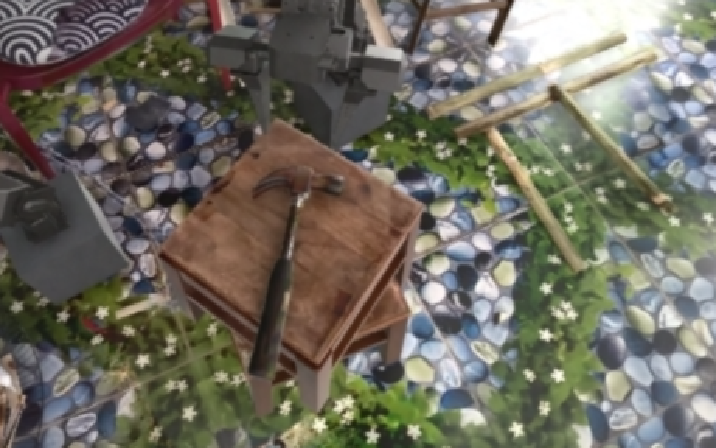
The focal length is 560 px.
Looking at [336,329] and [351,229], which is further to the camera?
[351,229]

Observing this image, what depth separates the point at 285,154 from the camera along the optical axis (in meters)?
0.691

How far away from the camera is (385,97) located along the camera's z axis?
1082 mm

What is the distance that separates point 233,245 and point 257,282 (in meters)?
0.053

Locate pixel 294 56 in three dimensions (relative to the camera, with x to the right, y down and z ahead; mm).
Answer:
(-52, -136, 445)

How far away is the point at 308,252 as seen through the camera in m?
0.638

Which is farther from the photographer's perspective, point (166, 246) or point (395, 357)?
point (395, 357)

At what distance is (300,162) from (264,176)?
48mm

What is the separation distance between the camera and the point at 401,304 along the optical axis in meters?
0.750

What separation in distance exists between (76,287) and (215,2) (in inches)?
22.33

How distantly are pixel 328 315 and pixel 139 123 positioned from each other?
74.1 centimetres

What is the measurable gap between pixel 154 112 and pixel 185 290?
0.584 meters

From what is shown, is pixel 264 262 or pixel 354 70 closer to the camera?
pixel 354 70

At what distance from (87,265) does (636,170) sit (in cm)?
102.3

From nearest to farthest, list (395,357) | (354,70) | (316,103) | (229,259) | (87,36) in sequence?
(354,70)
(229,259)
(87,36)
(395,357)
(316,103)

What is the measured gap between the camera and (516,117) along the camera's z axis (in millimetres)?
1194

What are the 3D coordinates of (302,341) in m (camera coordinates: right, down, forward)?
(-0.060, 0.123, 0.595)

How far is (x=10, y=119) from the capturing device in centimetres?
83.0

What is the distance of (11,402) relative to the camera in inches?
33.68

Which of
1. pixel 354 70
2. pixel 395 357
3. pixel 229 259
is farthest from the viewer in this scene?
pixel 395 357

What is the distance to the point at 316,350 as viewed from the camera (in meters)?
0.592

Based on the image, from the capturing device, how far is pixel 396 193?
0.678 m

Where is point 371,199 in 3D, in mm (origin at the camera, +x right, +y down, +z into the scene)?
(15, -29, 672)
